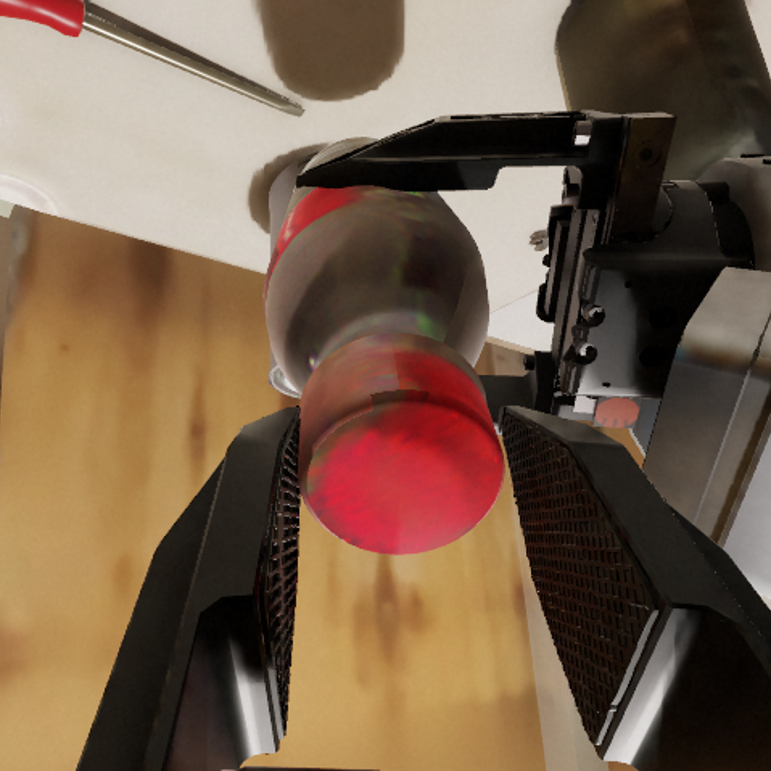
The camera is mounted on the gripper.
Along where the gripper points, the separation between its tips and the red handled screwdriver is 19.1 cm.
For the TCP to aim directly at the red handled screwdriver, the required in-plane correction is 13.3 cm to the left and 7.4 cm up.
